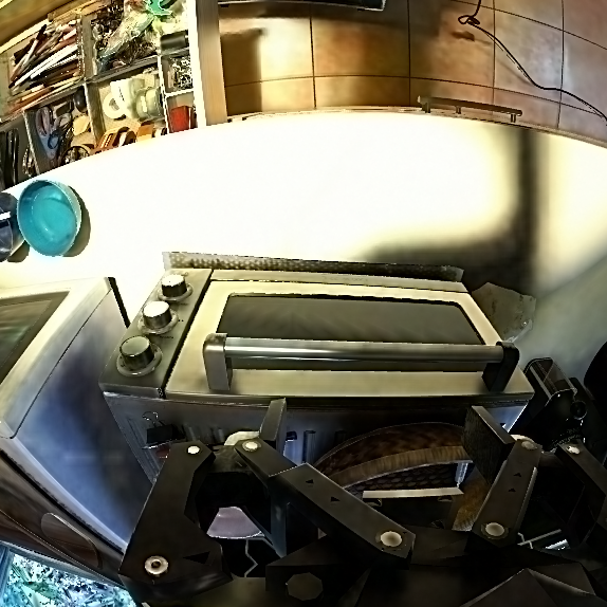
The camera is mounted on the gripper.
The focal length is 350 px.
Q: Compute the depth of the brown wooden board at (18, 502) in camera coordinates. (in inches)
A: 9.5 inches.
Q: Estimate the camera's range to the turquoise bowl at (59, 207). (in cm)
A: 41.7 centimetres.
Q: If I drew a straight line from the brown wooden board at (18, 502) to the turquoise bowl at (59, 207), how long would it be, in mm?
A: 396 millimetres.
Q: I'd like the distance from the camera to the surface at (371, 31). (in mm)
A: 982 millimetres.
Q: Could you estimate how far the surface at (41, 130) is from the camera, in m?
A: 0.499 metres.
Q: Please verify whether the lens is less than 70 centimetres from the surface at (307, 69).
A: No.
